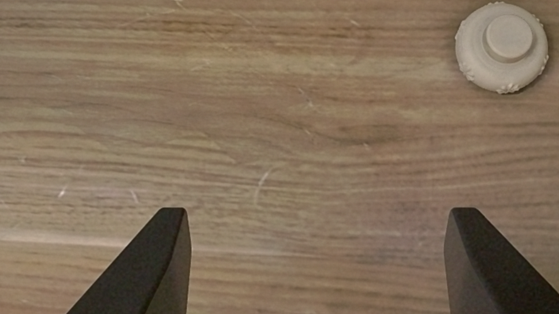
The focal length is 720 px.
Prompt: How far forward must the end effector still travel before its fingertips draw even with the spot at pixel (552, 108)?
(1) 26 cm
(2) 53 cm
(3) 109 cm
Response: (1) 26 cm

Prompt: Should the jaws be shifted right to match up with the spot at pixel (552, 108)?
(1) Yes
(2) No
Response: (1) Yes

